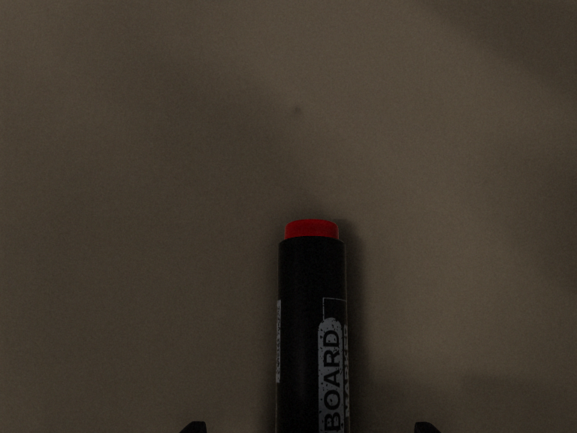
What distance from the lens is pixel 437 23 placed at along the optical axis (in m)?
0.165

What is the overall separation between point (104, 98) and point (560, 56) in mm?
149

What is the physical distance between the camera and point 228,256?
144 mm

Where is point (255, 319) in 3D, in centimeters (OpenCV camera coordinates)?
(-0.9, 2.9, 13.8)

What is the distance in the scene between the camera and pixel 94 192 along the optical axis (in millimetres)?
152

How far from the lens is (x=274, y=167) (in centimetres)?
15.2

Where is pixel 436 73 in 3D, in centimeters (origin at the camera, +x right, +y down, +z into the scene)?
(4.8, -4.6, 15.9)

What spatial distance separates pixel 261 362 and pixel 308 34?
107 millimetres

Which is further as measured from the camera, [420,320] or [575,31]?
[575,31]

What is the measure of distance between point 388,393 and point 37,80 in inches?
5.83

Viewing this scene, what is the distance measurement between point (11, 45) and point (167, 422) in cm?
13.5

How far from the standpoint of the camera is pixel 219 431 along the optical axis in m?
0.130

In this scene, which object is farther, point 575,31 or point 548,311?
point 575,31

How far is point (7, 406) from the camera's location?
0.440ft

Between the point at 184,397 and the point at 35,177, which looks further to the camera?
the point at 35,177

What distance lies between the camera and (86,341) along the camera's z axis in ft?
0.454

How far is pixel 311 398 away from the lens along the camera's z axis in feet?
0.375
